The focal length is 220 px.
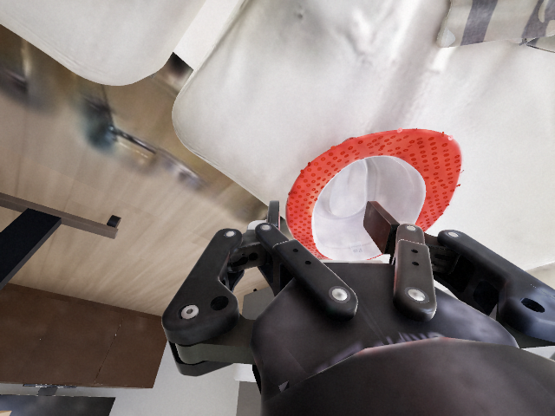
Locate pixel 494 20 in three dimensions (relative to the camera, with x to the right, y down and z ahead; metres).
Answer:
(0.185, -0.160, 0.187)

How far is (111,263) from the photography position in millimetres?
1614

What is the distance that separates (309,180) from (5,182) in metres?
1.516

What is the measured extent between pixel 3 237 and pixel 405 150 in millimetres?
1413

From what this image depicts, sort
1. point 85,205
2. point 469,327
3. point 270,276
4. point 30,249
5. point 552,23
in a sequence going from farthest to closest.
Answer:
point 85,205 → point 30,249 → point 552,23 → point 270,276 → point 469,327

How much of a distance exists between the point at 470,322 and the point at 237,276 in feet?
0.314

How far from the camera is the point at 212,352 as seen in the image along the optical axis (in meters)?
0.072

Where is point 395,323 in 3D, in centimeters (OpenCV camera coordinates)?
(3.8, 3.7, 7.0)

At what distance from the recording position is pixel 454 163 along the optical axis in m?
0.231

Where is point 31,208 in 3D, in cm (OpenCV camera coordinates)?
(-110.3, 0.2, 98.2)

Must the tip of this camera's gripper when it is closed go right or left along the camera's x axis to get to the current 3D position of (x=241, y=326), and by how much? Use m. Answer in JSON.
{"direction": "left", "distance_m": 0.045}

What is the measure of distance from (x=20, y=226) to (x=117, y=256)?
64.8cm

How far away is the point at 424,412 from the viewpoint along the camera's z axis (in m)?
0.031

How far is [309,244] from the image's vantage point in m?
0.333

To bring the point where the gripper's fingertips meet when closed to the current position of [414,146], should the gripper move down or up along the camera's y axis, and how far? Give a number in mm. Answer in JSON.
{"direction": "up", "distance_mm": 61}

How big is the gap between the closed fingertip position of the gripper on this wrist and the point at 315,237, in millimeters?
164

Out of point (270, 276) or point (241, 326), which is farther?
point (270, 276)

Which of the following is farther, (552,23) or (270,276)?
(552,23)

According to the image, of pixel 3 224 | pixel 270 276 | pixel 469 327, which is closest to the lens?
pixel 469 327

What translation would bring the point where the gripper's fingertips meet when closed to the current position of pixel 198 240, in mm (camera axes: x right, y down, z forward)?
(-526, 202, 1190)

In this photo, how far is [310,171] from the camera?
228 millimetres

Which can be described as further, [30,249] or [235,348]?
[30,249]

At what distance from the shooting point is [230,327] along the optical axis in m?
0.073

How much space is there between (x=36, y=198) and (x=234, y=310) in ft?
5.144

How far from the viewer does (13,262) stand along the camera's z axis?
0.861m

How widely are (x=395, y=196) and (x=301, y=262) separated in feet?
1.009

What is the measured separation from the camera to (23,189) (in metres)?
1.049
